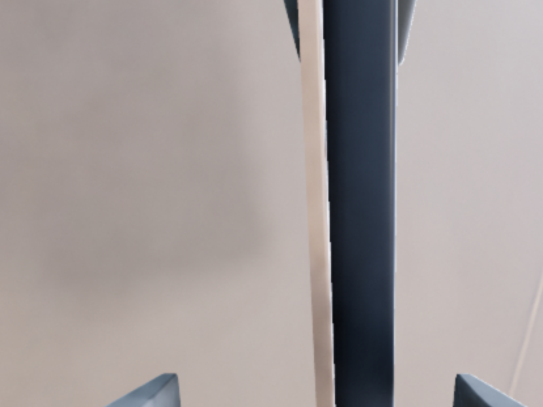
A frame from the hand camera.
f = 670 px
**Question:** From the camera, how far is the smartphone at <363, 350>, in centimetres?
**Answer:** Estimated at 11.9 centimetres.

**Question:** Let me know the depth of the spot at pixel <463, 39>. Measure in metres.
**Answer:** Looks like 0.447 metres.

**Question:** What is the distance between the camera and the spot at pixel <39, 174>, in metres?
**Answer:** It's roughly 0.358 metres from the lens.

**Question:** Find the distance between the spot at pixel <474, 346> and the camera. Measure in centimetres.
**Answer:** Depth: 47.6 centimetres.

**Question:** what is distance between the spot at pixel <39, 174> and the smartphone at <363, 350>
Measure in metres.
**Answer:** The distance is about 0.279 metres.

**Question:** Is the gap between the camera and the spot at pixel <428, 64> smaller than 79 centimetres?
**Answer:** yes

